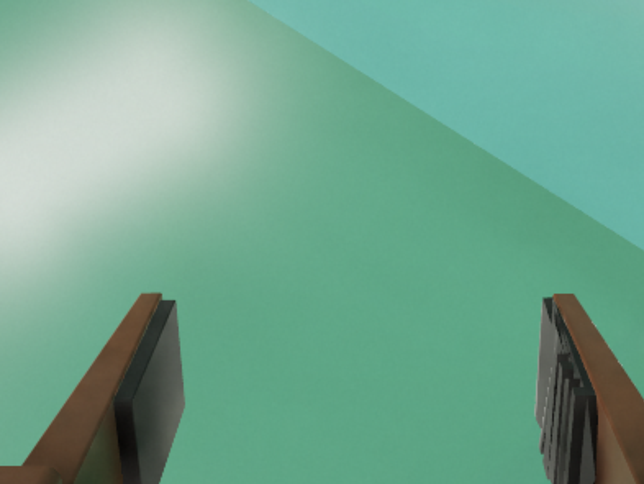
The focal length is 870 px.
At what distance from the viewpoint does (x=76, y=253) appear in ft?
1.274

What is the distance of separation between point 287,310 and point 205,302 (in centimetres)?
3.7

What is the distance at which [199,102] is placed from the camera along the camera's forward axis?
1.078 ft

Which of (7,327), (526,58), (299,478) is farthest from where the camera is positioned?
(299,478)

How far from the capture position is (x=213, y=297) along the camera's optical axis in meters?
0.389

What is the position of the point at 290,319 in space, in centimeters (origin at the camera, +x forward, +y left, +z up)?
(38.9, 1.4, -3.4)

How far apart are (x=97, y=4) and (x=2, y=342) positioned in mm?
196

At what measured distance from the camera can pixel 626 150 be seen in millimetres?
307

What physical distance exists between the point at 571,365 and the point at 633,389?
0.47 inches

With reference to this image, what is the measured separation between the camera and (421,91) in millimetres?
308

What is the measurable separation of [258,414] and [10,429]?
0.465ft

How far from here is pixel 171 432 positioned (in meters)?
0.172

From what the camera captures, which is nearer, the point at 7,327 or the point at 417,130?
the point at 417,130

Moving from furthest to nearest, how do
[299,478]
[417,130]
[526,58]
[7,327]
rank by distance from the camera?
1. [299,478]
2. [7,327]
3. [417,130]
4. [526,58]

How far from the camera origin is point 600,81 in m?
0.292

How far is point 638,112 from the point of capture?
29.7cm

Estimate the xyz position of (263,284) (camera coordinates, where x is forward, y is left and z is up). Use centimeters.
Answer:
(37.9, 2.5, -1.8)

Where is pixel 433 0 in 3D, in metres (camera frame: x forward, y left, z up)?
(0.286, -0.037, 0.081)

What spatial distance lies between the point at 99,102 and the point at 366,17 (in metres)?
0.112

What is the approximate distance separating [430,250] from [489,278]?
1.07 inches

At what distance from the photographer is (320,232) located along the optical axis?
0.356m

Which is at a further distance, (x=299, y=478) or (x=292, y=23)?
(x=299, y=478)
